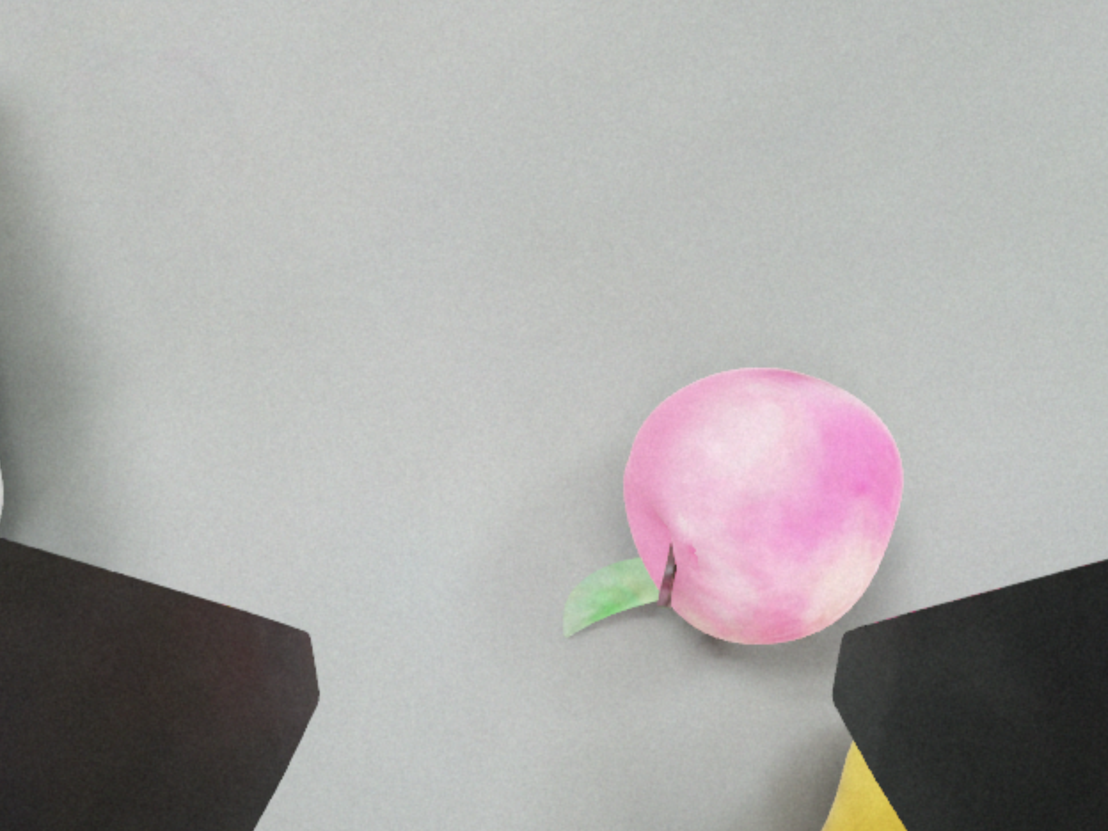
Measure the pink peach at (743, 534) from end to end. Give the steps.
Physical span ≈ 7.1 cm
Endpoints: (702, 632), (810, 376)
Span in the image = √((810 - 702)² + (632 - 376)²) = 278 px
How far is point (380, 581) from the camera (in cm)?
21.2
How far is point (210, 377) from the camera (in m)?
0.240
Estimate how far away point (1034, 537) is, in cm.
21.9
